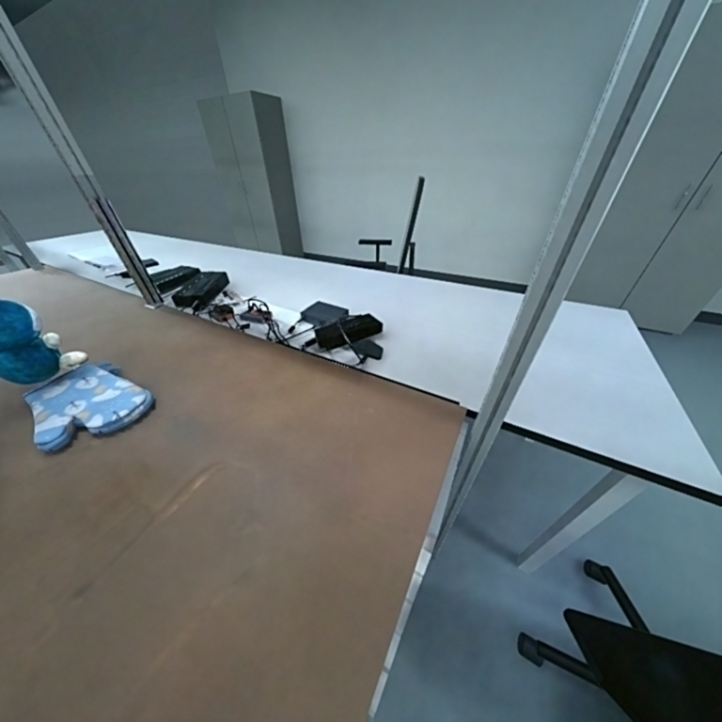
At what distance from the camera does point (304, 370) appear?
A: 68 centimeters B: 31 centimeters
A
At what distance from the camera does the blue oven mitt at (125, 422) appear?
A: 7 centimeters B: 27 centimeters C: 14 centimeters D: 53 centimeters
D
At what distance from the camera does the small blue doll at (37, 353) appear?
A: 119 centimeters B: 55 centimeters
B
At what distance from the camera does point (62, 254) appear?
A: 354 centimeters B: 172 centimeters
B
